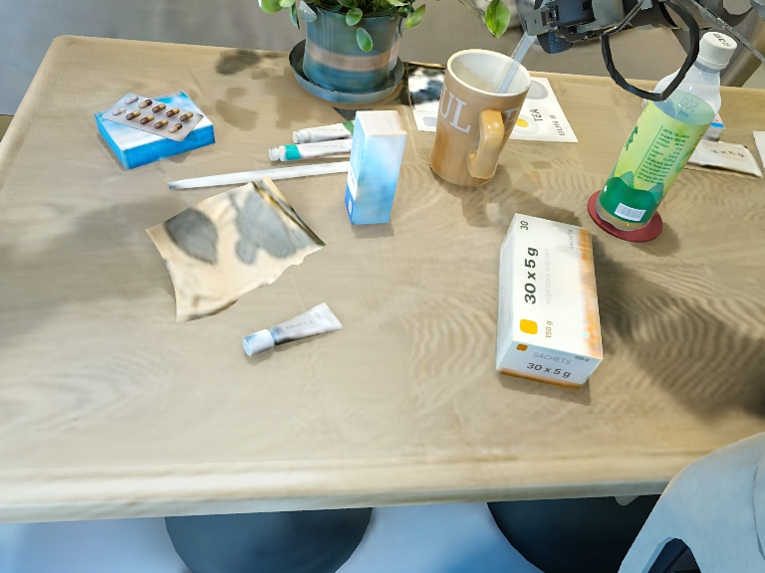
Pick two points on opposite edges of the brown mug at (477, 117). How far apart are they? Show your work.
True span: about 14.9 cm
Opposite edges: (461, 185), (494, 51)
Span in pixels = sqrt((494 - 461)^2 + (185 - 51)^2) = 138 px
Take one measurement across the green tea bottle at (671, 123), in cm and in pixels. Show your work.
True span: about 18.5 cm
Opposite edges: (611, 223), (707, 66)
Span in pixels = sqrt((707 - 611)^2 + (223 - 66)^2) = 184 px
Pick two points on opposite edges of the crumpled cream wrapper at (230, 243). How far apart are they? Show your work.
True span: about 9.9 cm
Opposite edges: (207, 199), (254, 289)
Span in pixels = sqrt((254 - 207)^2 + (289 - 199)^2) = 102 px
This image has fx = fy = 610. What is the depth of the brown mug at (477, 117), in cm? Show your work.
Depth = focal length * true span / span in pixels = 610 * 14.9 / 138 = 65.9 cm
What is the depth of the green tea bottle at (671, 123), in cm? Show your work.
Depth = focal length * true span / span in pixels = 610 * 18.5 / 184 = 61.3 cm
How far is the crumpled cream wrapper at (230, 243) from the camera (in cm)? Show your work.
Depth = focal length * true span / span in pixels = 610 * 9.9 / 102 = 59.2 cm
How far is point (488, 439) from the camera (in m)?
0.502
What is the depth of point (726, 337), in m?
0.613
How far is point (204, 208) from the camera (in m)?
0.578
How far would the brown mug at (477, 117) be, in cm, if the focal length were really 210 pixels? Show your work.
Depth = focal length * true span / span in pixels = 210 * 14.9 / 138 = 22.7 cm
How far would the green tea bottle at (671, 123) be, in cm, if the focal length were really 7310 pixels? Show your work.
Depth = focal length * true span / span in pixels = 7310 * 18.5 / 184 = 735.0 cm
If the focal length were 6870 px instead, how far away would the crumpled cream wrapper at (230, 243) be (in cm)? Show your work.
Depth = focal length * true span / span in pixels = 6870 * 9.9 / 102 = 666.8 cm
